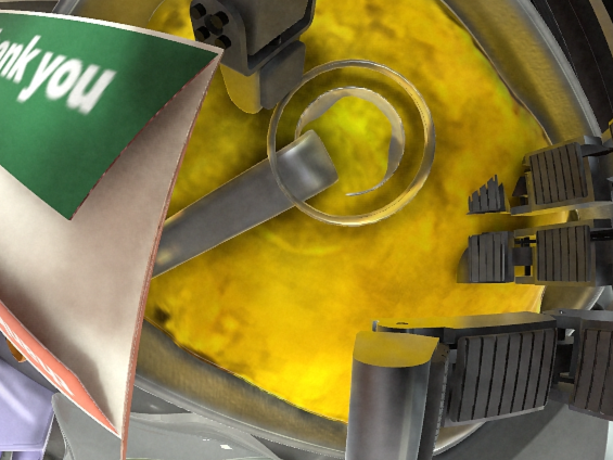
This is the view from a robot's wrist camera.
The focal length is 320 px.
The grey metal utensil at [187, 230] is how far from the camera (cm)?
12.2
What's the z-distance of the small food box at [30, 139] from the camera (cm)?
4.5
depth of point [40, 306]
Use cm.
7.2
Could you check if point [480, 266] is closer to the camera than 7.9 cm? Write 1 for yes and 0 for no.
0
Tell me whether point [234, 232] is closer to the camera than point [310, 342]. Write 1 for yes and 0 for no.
1
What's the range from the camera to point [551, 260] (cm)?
10.0
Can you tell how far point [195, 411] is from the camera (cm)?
11.9
